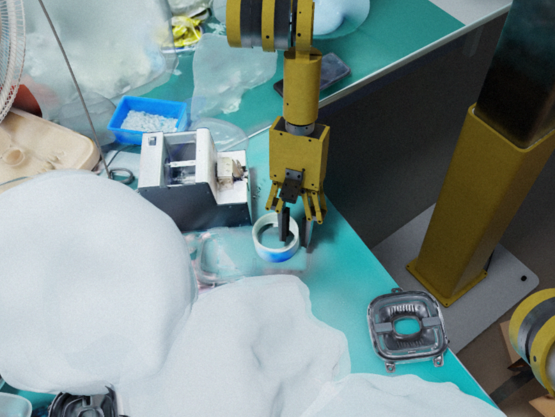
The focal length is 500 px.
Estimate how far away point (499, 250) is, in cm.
171.2
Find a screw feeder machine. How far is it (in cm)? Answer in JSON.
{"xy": [208, 199], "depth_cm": 87.6}
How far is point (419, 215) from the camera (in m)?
1.797
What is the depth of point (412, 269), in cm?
168.1
